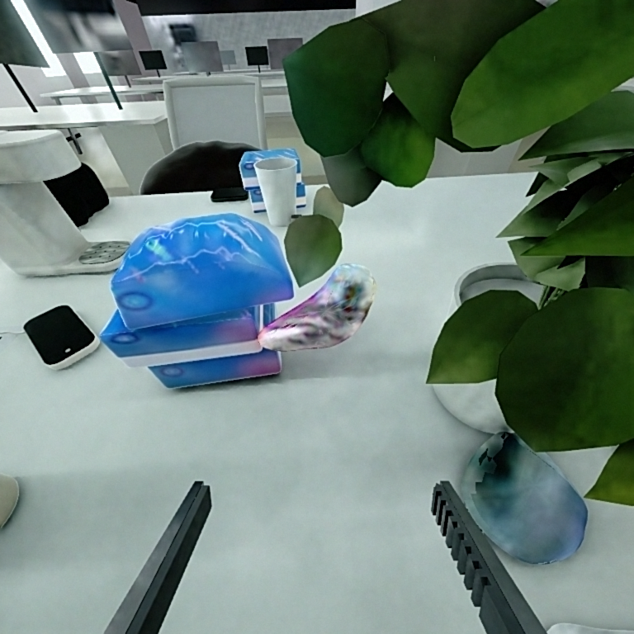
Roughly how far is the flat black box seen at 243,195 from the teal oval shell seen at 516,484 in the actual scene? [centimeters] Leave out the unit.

76.5

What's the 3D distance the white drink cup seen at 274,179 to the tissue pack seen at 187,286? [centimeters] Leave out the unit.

39.0

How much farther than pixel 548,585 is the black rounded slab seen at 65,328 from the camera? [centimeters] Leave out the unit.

17.6

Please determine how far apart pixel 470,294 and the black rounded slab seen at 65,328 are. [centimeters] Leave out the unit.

51.8

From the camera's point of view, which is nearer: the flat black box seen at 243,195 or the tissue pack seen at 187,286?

tissue pack

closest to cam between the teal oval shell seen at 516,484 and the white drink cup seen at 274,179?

teal oval shell

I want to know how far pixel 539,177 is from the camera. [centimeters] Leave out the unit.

19.4

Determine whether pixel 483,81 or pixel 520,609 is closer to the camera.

pixel 520,609

